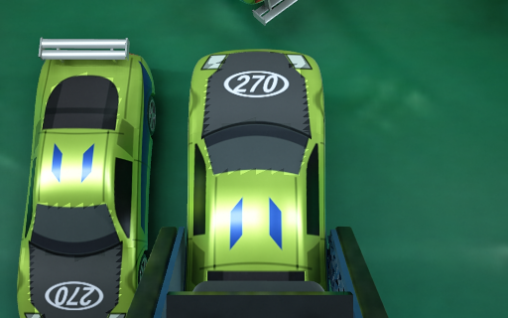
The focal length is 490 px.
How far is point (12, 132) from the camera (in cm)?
26.0
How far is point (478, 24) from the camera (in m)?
0.275
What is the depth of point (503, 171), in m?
0.256
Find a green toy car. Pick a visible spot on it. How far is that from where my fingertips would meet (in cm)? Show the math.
Where the fingertips would meet: pixel (256, 249), depth ≈ 18.9 cm
Green toy car: pixel (240, 176), depth ≈ 17.3 cm
Ahead = object depth − fingertip depth = 17.3 − 18.9 = -1.6 cm
Right of the fingertips ≈ -0.6 cm
Down from the fingertips ≈ -2.8 cm
Distance = √(ahead² + right² + down²) = √((-1.6)² + (-0.6)² + (-2.8)²) = 3.3 cm
